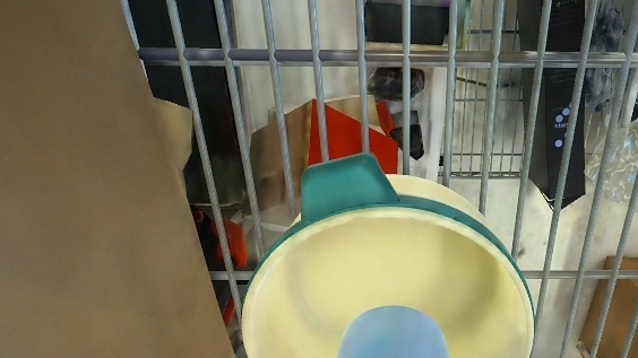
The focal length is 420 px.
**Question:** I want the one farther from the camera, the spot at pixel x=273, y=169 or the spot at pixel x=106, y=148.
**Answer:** The spot at pixel x=273, y=169, by depth.

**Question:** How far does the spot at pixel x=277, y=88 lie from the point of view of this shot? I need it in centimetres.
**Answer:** The depth is 20.5 cm.

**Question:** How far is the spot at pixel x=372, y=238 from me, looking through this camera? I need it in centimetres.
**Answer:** About 21.8 cm.

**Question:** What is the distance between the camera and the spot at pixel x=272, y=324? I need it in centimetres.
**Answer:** Approximately 20.5 cm.

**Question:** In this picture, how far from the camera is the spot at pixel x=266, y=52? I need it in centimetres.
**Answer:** Approximately 20.1 cm.

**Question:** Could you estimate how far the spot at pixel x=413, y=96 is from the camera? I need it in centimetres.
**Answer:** The depth is 58.3 cm.

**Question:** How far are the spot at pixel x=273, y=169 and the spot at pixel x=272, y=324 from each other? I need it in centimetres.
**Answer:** Looks like 22.0 cm.

